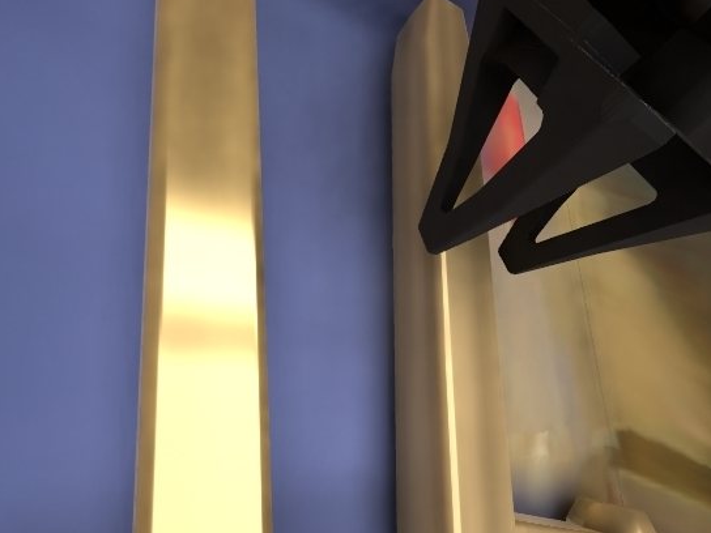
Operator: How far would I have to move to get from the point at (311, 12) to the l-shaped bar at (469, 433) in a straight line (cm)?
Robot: Looks like 21.5 cm.
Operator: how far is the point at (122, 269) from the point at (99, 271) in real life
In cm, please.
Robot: Looks like 0.6 cm.
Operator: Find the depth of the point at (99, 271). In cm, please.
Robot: Maybe 13.4 cm.
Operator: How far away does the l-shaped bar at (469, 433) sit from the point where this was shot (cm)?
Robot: It's about 14.1 cm away.
